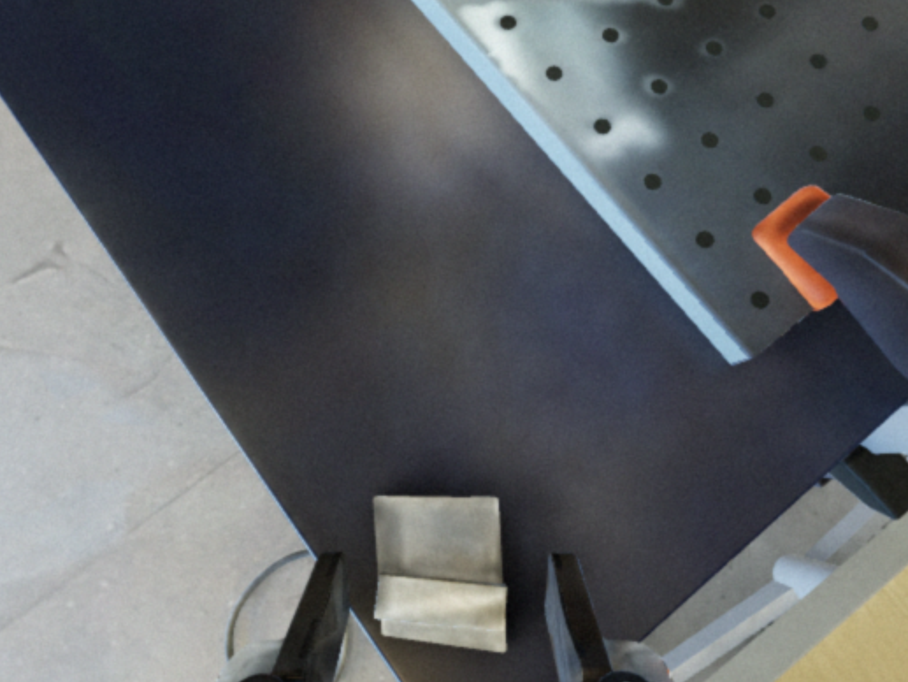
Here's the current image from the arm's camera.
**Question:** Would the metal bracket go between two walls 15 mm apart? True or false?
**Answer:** False.

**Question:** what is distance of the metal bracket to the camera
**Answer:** 148 mm.

